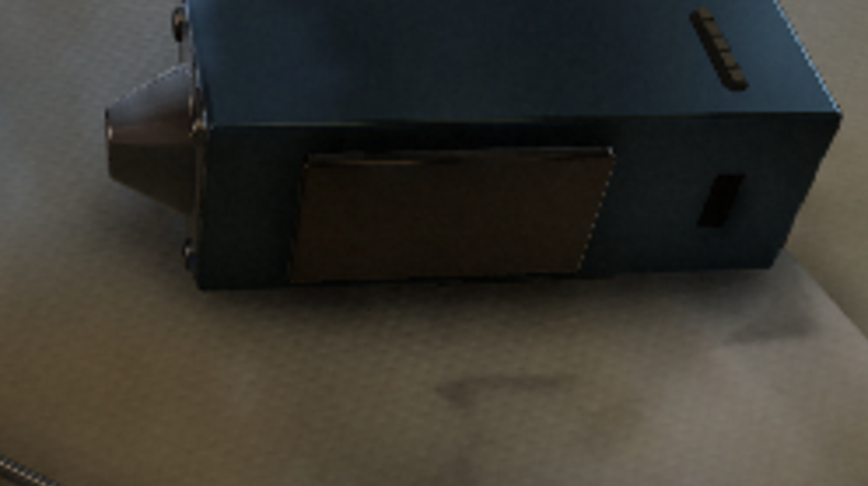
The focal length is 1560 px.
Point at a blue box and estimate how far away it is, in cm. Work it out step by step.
Position in the image: (390, 169)
Edge pixels: (105, 139), (833, 139)
Span in pixels = 833 - 105 = 728 px
True span ~ 14.0 cm
Distance = focal length * true span / span in pixels = 1560 * 14.0 / 728 = 30.0 cm
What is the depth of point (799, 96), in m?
0.303
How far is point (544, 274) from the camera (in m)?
0.321
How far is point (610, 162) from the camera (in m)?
0.294
